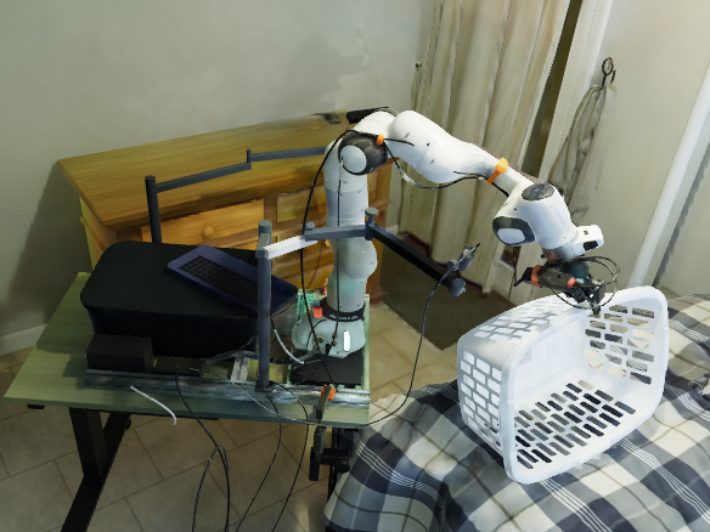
- What's nearer the camera in this picture, the white laundry basket near [540, 330] or the keyboard near [224, 269]?
- The white laundry basket.
- Depth estimate for the spot at pixel [252, 287], please. Use feet.
- 6.5 ft.
- Depth check: which is nearer the camera, the spot at pixel [473, 162] or the spot at pixel [367, 518]?
- The spot at pixel [473, 162].
- Estimate the true distance between the keyboard near [224, 269] and the white laundry basket near [540, 330]. Use feet.
- 3.1 ft.
- How far is the spot at pixel [473, 162] located from the spot at pixel [286, 154] (feet)?
- 3.0 ft.
- quick q: the spot at pixel [286, 154] farther from cam than the spot at pixel [376, 516]?
- Yes.
- Measure how far the spot at pixel [376, 516] and the spot at pixel [252, 287] are from each other. Use feet.
- 2.5 ft.
